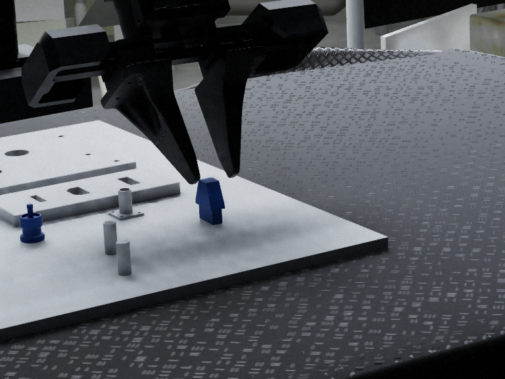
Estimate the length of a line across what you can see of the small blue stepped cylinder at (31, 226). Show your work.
True size ~ 2.4 cm
Endpoints: (31, 203), (32, 243)
Size in the image = sqrt((32 - 31)**2 + (243 - 203)**2) = 40 px
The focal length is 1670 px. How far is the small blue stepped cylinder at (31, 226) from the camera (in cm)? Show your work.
Distance from the camera = focal length * true size / size in the image = 1670 * 2.4 / 40 = 100.2 cm
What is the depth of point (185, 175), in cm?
101.1
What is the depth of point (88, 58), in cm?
97.6
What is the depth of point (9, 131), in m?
1.308
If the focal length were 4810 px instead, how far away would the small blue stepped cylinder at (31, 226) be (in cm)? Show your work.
Distance from the camera = focal length * true size / size in the image = 4810 * 2.4 / 40 = 288.6 cm
